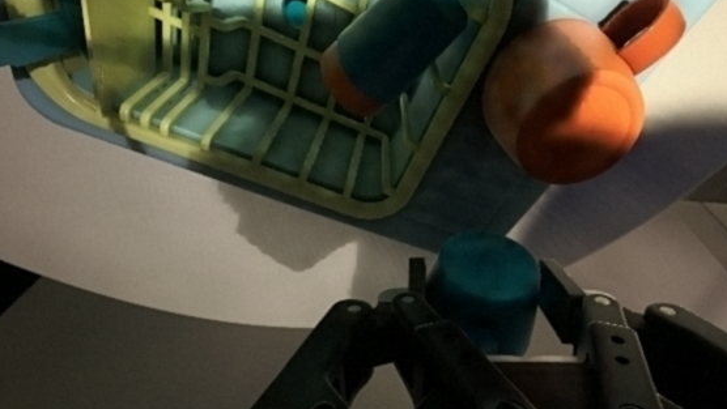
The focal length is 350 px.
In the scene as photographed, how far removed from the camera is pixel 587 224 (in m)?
0.318

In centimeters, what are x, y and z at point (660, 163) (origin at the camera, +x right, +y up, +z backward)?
(25.3, 3.4, -27.2)

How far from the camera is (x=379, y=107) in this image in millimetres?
198

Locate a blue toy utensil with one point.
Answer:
(51, 32)

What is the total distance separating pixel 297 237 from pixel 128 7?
229mm

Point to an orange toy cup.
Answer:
(561,92)

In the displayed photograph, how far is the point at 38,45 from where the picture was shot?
16.4 centimetres

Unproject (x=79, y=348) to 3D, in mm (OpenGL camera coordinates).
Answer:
(-546, -287, -753)

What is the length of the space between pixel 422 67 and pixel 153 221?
325 millimetres

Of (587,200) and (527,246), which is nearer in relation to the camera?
(587,200)

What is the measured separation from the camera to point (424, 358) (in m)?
0.094

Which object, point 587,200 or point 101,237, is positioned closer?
point 587,200

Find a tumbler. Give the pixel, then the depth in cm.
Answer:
[341,84], 18.7 cm

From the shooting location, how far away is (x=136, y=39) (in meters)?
0.197

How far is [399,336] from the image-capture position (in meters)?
0.117

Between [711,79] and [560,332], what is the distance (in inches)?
9.60

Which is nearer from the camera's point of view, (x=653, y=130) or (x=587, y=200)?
(x=653, y=130)

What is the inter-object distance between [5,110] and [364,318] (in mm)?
364

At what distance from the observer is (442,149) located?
0.594 feet

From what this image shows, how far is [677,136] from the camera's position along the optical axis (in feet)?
0.842

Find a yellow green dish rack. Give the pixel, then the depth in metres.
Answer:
[114, 50], 0.184 metres
